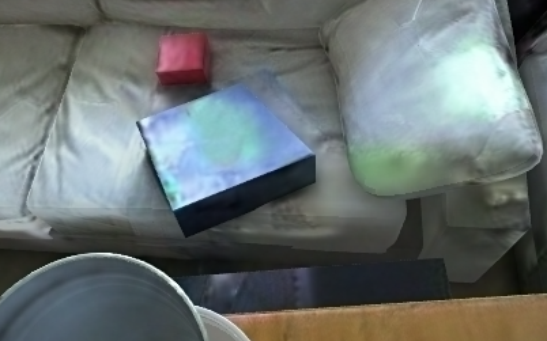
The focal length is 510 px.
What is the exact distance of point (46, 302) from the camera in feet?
0.65

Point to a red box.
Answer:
(192, 61)

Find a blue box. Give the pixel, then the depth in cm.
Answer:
[230, 147], 106.2 cm

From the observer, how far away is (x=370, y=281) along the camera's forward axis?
96.7 centimetres

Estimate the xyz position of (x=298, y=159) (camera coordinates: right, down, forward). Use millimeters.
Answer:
(49, -22, 1031)

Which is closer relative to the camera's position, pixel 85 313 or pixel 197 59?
pixel 85 313

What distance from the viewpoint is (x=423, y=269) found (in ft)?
3.18

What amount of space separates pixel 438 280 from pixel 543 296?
21.99 inches

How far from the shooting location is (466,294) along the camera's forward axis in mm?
1333

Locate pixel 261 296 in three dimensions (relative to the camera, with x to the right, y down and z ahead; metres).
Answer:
(-0.024, 0.241, 0.970)

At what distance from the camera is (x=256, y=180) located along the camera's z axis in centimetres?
102.0

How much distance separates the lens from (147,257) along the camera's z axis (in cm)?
144.4

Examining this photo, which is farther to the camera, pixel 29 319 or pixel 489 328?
pixel 489 328

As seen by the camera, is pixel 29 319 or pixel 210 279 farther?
pixel 210 279

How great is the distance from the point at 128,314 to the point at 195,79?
1077 millimetres

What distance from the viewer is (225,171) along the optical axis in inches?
40.48

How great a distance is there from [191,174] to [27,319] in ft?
2.76

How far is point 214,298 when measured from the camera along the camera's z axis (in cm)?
97.5

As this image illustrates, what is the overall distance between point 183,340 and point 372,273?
750 millimetres
